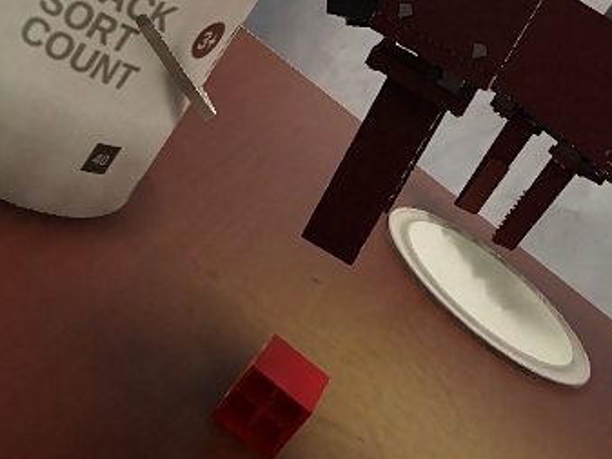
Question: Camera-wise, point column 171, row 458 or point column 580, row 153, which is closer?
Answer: Point column 171, row 458.

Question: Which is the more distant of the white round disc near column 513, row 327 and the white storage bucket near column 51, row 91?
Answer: The white round disc.

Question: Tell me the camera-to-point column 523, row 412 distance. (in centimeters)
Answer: 70.9 centimeters.

